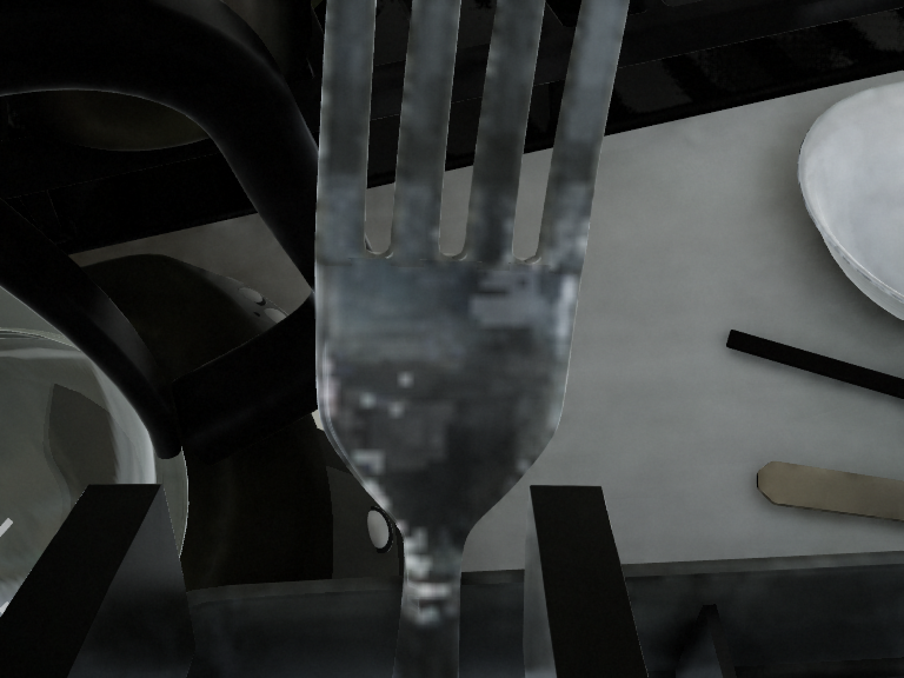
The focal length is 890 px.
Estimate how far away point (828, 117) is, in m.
0.355
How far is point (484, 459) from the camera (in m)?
0.094
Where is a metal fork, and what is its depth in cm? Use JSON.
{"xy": [483, 365], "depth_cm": 9.1}
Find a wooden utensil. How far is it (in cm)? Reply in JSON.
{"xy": [871, 493], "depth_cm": 29.0}
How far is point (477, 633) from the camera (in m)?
0.128
